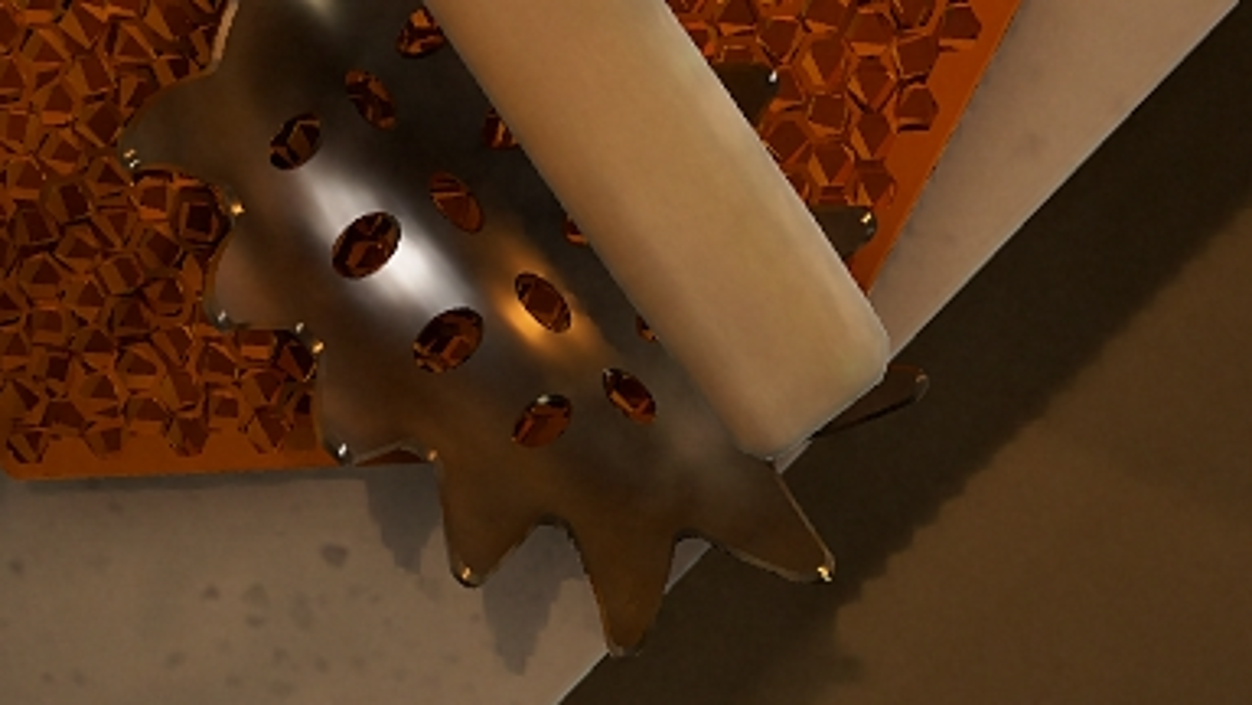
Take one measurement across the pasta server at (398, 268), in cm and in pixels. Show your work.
True size ≈ 7.8 cm
Opposite edges: (215, 30), (659, 606)
Size in pixels = sqrt((659 - 215)^2 + (606 - 30)^2) = 727 px
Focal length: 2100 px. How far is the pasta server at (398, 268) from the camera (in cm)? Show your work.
Depth = focal length * true size / size in pixels = 2100 * 7.8 / 727 = 22.5 cm
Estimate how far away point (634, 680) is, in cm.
47.6
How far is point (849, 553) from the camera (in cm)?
46.4
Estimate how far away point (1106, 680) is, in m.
0.470
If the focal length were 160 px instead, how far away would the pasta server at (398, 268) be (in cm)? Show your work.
Depth = focal length * true size / size in pixels = 160 * 7.8 / 727 = 1.7 cm
